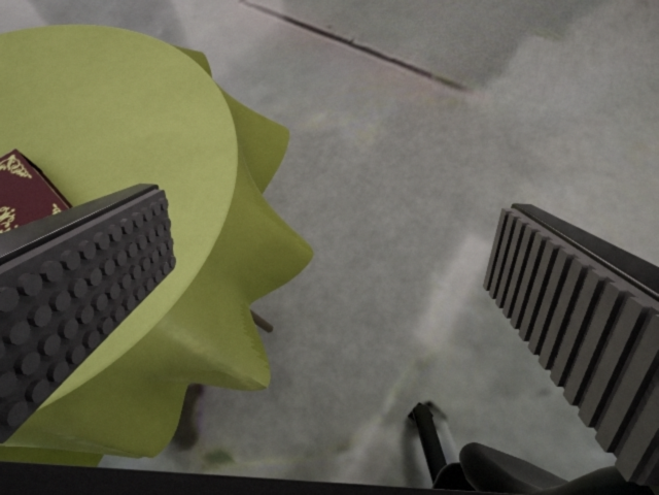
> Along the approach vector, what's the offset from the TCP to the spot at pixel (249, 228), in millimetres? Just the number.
344
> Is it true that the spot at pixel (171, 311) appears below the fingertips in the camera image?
yes
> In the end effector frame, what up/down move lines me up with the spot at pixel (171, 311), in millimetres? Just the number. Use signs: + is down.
+180
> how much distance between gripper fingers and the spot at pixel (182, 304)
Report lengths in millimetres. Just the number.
340
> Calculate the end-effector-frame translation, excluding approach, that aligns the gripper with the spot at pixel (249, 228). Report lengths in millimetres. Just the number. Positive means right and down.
(-119, +128)
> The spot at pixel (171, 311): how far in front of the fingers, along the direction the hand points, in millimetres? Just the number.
223
